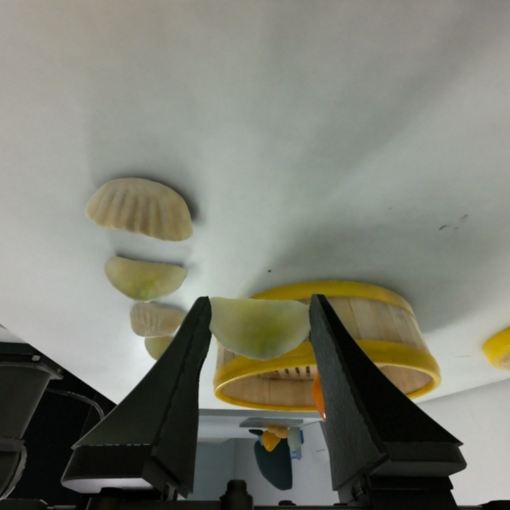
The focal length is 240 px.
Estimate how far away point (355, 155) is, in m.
0.123
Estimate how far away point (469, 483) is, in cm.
50.8
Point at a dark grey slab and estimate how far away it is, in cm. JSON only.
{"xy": [263, 423], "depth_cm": 104.6}
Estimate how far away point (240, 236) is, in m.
0.167
